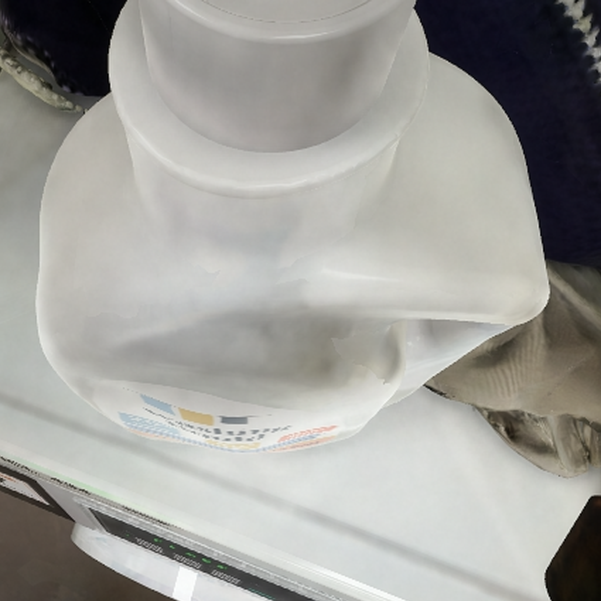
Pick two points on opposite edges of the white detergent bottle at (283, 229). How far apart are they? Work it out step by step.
Physical size ≈ 14.0 cm
Edge pixels: (39, 222), (539, 237)
Apparent size = sqrt((539 - 39)^2 + (237 - 222)^2) = 500 px
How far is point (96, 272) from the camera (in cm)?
15.1
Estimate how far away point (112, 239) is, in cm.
15.0
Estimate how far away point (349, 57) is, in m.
0.09
